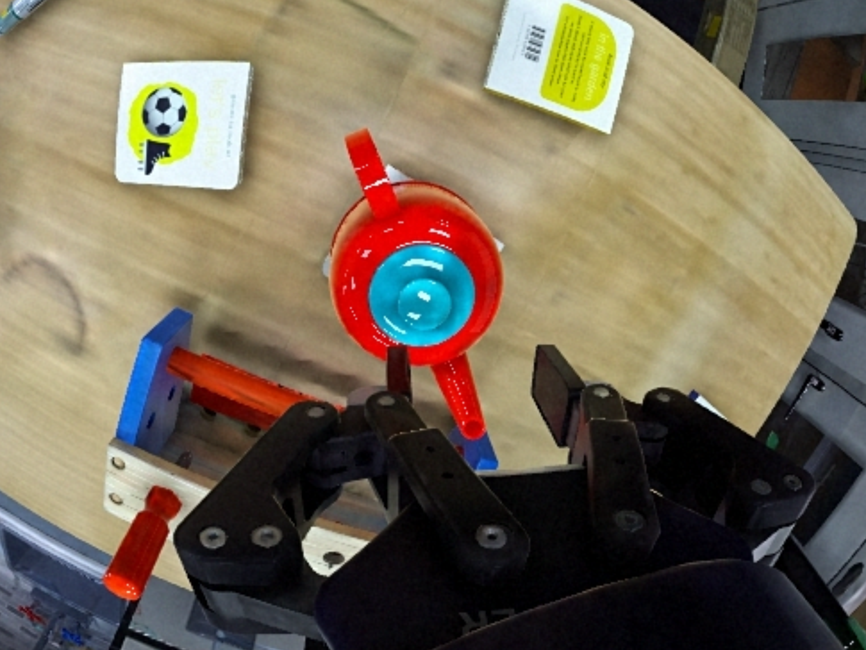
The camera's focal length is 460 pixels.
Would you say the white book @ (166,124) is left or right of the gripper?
Left

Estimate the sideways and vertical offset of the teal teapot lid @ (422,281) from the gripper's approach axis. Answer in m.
0.014 meters left, 0.014 meters up

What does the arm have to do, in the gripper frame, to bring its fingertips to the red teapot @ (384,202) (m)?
0.033 meters left, 0.051 meters up, 0.075 meters forward

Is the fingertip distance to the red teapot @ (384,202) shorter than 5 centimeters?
No

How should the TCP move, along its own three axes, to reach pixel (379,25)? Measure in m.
0.038 meters left, 0.167 meters up, 0.173 meters forward

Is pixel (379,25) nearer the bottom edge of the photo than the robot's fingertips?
No

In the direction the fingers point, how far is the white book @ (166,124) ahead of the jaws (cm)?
15.5 centimeters

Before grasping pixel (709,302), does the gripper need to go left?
No

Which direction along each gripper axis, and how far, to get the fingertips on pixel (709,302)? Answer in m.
0.265 meters right, 0.040 meters down, 0.187 meters forward

